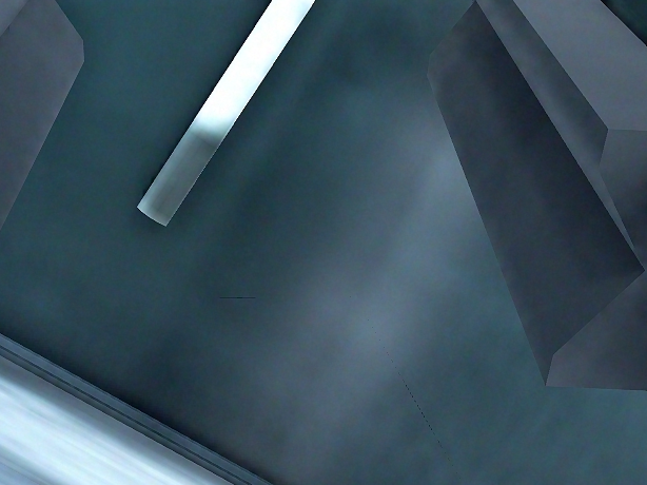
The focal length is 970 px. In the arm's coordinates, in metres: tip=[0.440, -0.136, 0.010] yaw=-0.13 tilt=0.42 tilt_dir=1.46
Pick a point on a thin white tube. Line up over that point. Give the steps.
Thin white tube: at (290, 14)
Spot straight below the gripper: (259, 6)
Offset right in the picture ≈ 0.004 m
Offset up in the picture ≈ -0.001 m
Picture right, in the arm's axes = (cos(yaw), sin(yaw)) = (cos(-0.13), sin(-0.13)) = (0.992, -0.130)
Picture up, in the arm's axes = (-sin(yaw), cos(yaw)) = (0.130, 0.992)
Move = offset right · picture right + offset up · picture up = 0.004 · (0.992, -0.130) + (-0.001) · (0.130, 0.992) = (0.004, -0.002) m
Target = tip + move = (0.440, -0.136) + (0.004, -0.002) = (0.444, -0.138) m
Length of the move = √(0.004² + (-0.002)²) = 0.004 m
Lined up already (within 0.02 m)? 0.004 < 0.02, so yes
